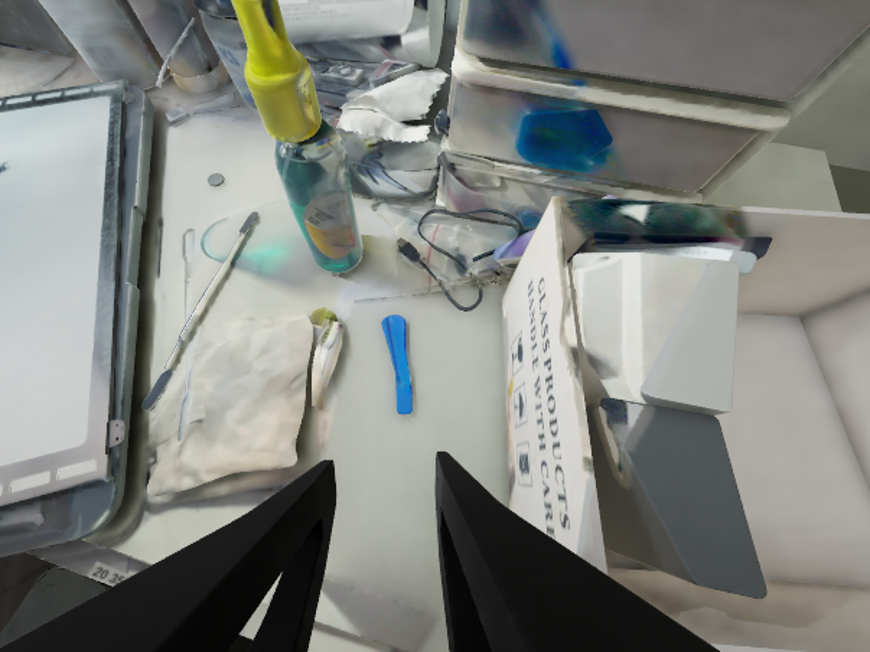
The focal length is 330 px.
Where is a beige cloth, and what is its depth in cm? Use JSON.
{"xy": [273, 345], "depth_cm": 22.5}
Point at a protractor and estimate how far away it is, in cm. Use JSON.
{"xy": [12, 68], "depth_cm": 34.0}
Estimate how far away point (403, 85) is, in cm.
22.6
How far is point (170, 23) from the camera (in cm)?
28.1
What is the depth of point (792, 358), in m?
0.225
